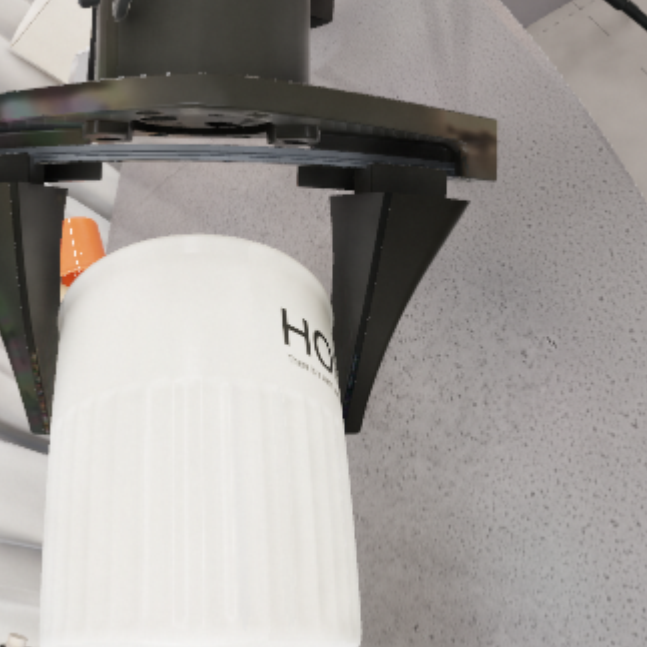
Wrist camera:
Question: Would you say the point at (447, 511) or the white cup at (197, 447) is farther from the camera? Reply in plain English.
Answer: Between the point at (447, 511) and the white cup at (197, 447), the more distant from the lens is the point at (447, 511).

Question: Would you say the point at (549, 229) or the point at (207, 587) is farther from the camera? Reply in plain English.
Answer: Between the point at (549, 229) and the point at (207, 587), the more distant from the lens is the point at (549, 229).

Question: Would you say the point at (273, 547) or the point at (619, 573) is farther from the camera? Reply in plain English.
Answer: Between the point at (273, 547) and the point at (619, 573), the more distant from the lens is the point at (619, 573).

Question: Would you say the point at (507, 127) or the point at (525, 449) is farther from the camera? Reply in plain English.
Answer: Between the point at (507, 127) and the point at (525, 449), the more distant from the lens is the point at (507, 127).

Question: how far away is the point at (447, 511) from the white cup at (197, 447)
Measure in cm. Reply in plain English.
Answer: Measured point to point, the white cup at (197, 447) and the point at (447, 511) are 30.4 centimeters apart.

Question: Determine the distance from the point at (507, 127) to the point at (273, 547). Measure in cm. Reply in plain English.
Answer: The point at (507, 127) and the point at (273, 547) sit about 46.5 centimeters from each other.

